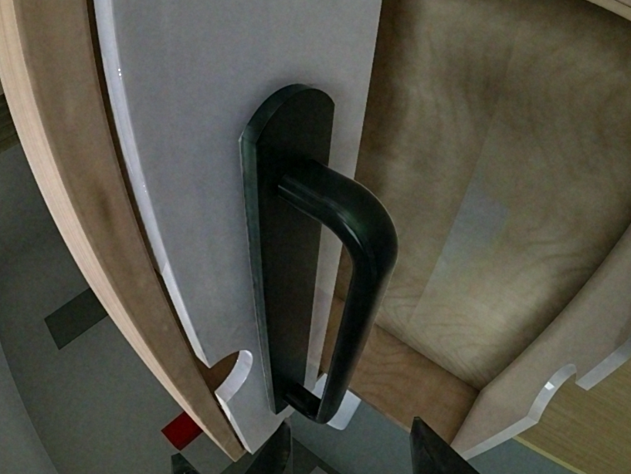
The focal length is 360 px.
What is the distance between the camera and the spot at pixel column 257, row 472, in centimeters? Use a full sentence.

The spot at pixel column 257, row 472 appears at a camera distance of 7.3 centimetres.

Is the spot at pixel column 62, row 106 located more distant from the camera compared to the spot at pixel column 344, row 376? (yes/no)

no

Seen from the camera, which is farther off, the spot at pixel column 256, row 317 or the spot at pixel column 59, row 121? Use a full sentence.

Of the two, the spot at pixel column 256, row 317 and the spot at pixel column 59, row 121, the farther is the spot at pixel column 256, row 317.

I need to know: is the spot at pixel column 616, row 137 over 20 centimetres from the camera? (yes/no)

no

